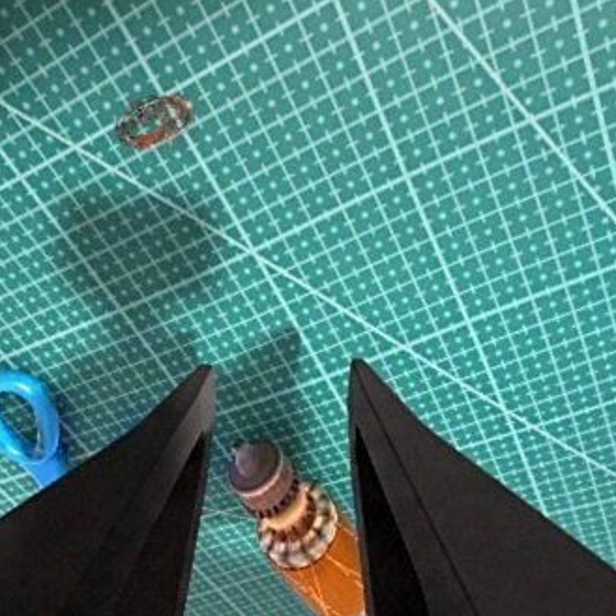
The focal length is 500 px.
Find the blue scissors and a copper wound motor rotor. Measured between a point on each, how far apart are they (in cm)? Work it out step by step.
Blue scissors: at (42, 461), depth ≈ 19.5 cm
Copper wound motor rotor: at (322, 543), depth ≈ 17.6 cm
Gap across the image ≈ 11.0 cm
Depth gap = 19.5 − 17.6 = 1.9 cm
Straight-line distance = √(gap across the image² + depth gap²) = √(11.0² + 1.9²) = 11.2 cm
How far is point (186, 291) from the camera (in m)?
0.16
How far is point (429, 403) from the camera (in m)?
0.18
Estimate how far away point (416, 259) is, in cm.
15.6
